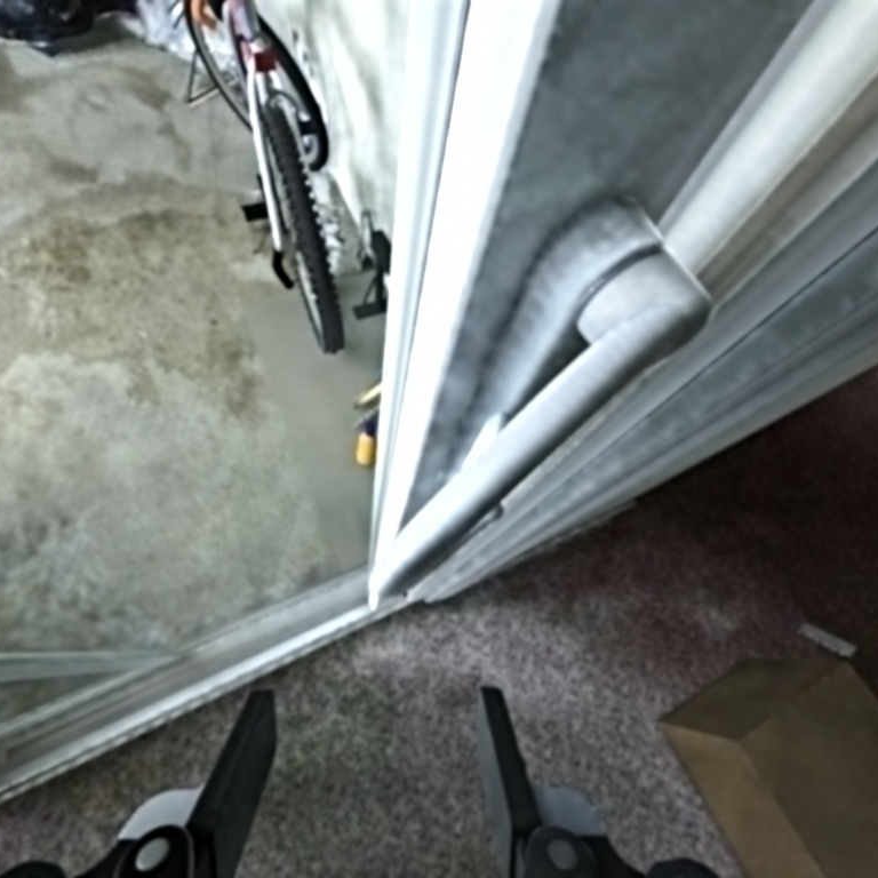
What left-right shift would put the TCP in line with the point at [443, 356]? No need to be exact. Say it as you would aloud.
Two centimetres to the right
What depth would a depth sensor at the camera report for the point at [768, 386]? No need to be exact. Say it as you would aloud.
Twenty centimetres
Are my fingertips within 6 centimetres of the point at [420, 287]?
No
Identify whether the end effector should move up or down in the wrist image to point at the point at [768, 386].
Up
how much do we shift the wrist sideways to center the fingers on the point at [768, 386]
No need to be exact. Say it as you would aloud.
Eighteen centimetres to the right
